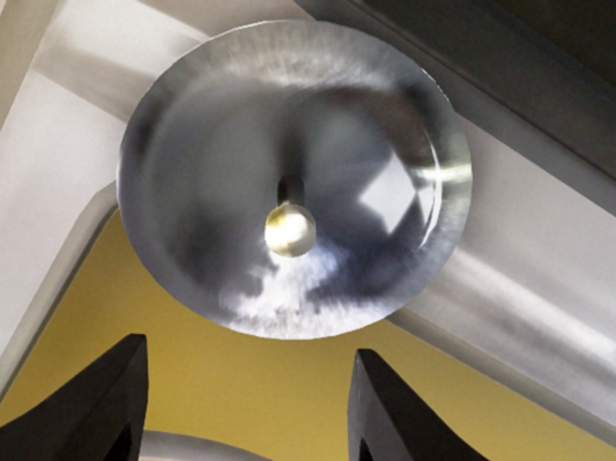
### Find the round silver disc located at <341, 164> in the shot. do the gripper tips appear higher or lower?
lower

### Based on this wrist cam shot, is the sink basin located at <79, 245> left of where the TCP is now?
yes

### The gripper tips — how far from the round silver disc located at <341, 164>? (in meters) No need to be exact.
about 0.05 m

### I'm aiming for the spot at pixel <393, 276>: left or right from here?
right

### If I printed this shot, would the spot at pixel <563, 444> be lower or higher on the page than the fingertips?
lower

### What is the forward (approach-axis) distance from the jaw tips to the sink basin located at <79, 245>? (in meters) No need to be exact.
about 0.05 m

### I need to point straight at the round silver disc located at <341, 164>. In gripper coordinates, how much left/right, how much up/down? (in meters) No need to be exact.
right 0.02 m, up 0.02 m

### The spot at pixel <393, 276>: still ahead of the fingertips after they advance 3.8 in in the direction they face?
no

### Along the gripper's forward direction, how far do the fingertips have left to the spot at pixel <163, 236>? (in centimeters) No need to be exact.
about 4 cm

